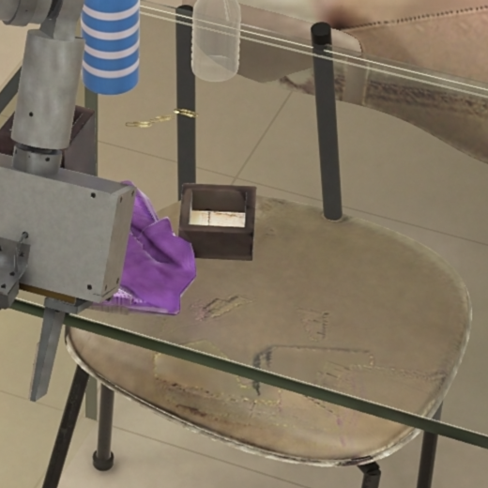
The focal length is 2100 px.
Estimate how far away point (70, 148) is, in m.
2.151
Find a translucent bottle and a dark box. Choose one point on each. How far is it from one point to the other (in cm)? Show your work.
Translucent bottle: pixel (221, 28), depth ≈ 232.0 cm
Dark box: pixel (227, 223), depth ≈ 217.8 cm
Gap in the image plane ≈ 22.5 cm
Depth gap = 232.0 - 217.8 = 14.2 cm
Straight-line distance = sqrt(gap in the image plane^2 + depth gap^2) = sqrt(22.5^2 + 14.2^2) = 26.6 cm
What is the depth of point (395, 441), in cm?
238.6
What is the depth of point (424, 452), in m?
2.743
